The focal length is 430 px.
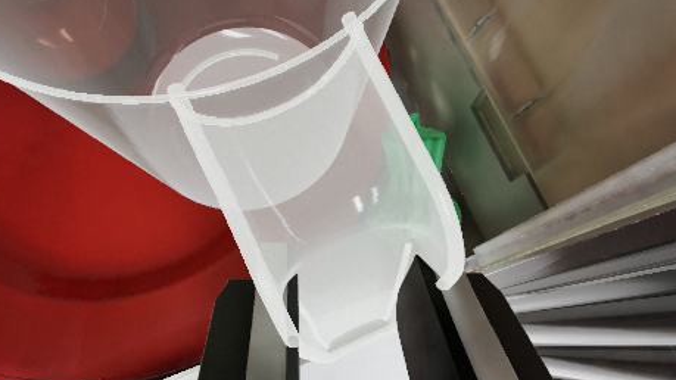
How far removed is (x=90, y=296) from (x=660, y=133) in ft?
0.662

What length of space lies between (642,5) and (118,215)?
7.95 inches

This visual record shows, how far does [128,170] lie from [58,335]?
0.080 m

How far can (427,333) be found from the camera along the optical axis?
62 millimetres

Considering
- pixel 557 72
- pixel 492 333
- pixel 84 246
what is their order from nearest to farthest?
pixel 492 333, pixel 557 72, pixel 84 246

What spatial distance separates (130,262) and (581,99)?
0.186 meters

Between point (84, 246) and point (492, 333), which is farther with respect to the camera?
point (84, 246)

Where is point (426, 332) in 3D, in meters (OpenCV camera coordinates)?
(0.013, 0.021, 0.063)

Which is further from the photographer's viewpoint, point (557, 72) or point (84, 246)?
point (84, 246)

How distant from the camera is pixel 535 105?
16.1cm

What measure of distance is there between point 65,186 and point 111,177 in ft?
0.071

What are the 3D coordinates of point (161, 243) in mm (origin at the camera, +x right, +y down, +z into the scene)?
(-82, 26, 192)

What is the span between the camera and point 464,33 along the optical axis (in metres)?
0.179

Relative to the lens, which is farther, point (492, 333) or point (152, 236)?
point (152, 236)

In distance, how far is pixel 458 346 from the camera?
5.2 cm

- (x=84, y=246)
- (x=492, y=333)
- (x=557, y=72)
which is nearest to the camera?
(x=492, y=333)

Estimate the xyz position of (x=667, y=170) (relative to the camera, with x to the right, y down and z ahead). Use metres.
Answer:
(0.060, -0.003, 0.084)

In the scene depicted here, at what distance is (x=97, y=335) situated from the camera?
16.1 centimetres

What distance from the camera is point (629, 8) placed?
0.393ft

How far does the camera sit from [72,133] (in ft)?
0.678

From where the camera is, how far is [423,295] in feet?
0.211

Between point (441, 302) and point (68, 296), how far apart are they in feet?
0.566

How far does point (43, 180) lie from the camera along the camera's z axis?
7.81 inches
